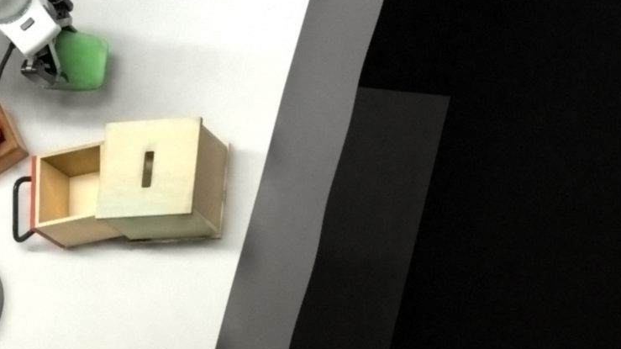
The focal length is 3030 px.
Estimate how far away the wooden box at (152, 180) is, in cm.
441.6
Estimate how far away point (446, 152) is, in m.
5.06
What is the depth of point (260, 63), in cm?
439.9
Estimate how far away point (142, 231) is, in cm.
431.6
